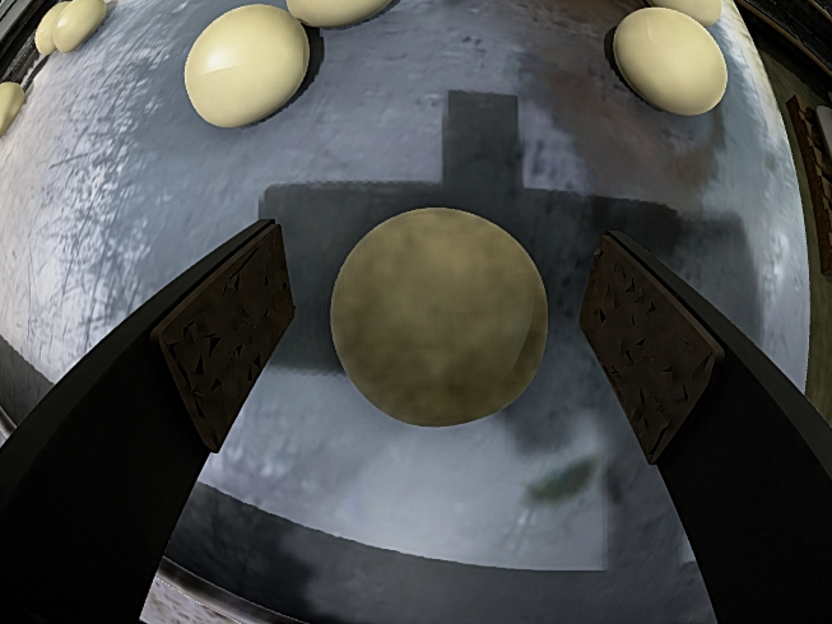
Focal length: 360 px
would the raw dough ball @ <437, 302> be more than 100 mm across
No.
If I'm looking through this camera, how far away is the raw dough ball @ <437, 302>?
Approx. 74 mm.
